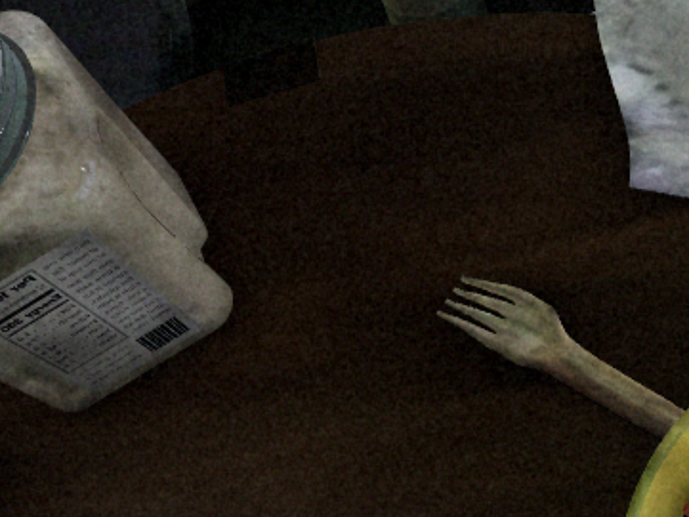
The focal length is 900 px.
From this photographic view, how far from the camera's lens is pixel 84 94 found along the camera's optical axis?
331 millimetres

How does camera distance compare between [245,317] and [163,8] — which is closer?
[245,317]

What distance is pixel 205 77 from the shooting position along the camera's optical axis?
0.470 metres

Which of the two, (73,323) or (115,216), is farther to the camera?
(73,323)

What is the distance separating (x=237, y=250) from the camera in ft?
1.375

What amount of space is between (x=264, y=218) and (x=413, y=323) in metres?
0.092

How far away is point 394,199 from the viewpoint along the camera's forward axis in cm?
40.8

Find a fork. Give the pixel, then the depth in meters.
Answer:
(531, 321), 0.351 meters

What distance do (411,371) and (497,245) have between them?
0.066 metres

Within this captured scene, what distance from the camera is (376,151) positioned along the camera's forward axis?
1.384 feet

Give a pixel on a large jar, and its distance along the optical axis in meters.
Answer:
[10,277], 0.312 meters

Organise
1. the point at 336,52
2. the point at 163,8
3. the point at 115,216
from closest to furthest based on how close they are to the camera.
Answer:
the point at 115,216, the point at 336,52, the point at 163,8

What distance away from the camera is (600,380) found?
1.128 ft

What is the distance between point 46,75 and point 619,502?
254mm

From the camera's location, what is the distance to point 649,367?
1.123 ft

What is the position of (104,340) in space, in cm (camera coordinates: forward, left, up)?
(36.5, 9.6, -3.3)

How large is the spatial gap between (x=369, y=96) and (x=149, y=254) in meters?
0.149

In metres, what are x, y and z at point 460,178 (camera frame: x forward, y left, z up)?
(0.403, -0.052, 0.035)

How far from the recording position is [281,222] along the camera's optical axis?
419 millimetres
